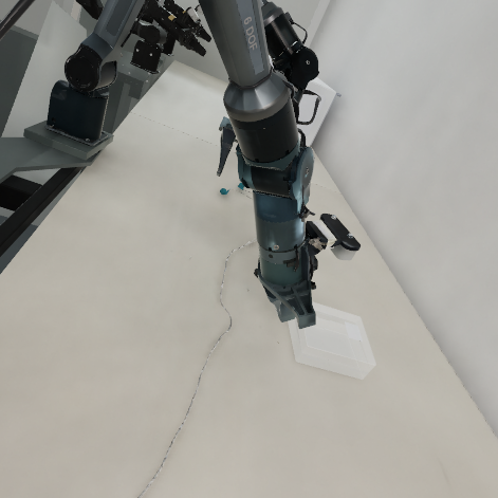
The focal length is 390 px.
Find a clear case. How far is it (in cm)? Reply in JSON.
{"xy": [335, 329], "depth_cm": 55.8}
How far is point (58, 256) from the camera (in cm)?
51.3
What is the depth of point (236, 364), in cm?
48.1
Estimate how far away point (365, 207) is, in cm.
112.4
